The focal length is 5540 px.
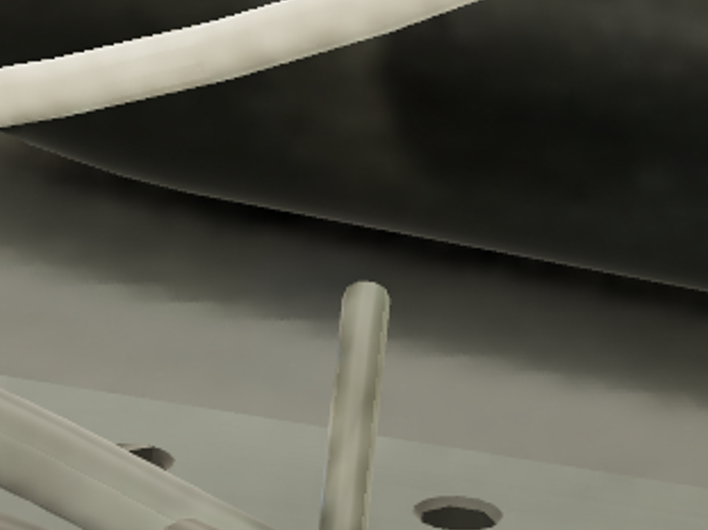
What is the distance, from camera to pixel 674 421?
0.468 m

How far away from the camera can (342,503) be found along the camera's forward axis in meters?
0.336

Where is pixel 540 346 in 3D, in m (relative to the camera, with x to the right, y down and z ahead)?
(0.016, 0.007, 0.483)

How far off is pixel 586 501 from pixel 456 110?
81 mm

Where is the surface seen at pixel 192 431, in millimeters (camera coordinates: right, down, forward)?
(-12, 13, 417)

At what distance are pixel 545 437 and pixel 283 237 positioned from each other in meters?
0.051

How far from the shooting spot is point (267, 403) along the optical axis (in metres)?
0.467

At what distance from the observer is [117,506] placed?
331 mm

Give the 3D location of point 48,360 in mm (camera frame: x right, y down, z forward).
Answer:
(-26, 8, 474)

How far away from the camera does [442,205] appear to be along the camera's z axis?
490mm

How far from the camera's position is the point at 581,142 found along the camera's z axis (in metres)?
0.479

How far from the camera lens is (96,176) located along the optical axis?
0.519 metres

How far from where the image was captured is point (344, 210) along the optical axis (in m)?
0.498

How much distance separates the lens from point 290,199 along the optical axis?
1.639 ft
